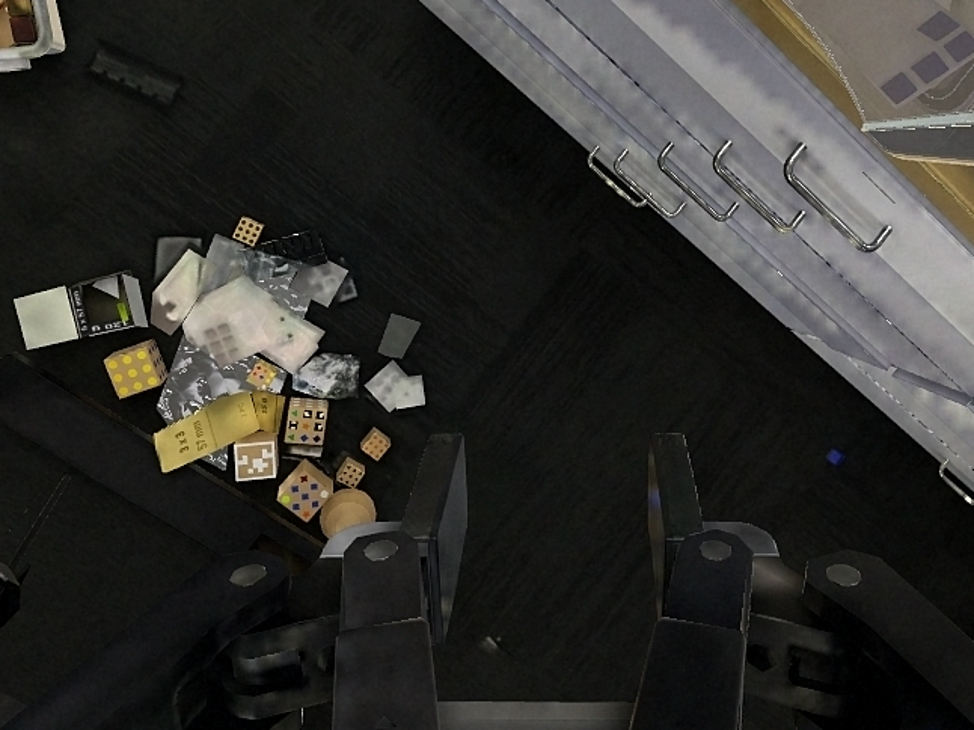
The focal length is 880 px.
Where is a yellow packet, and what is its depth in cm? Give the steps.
Position in the image: (216, 415)
Edge pixels: (155, 447), (284, 402)
Size in the image = √((284 - 155)² + (447 - 402)²) = 137 px
Real size ≈ 18.3 cm
Depth = focal length · real size / size in the image = 880 · 18.3 / 137 = 117.5 cm
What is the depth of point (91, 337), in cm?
122.7
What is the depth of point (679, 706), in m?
0.10
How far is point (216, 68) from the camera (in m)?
1.24
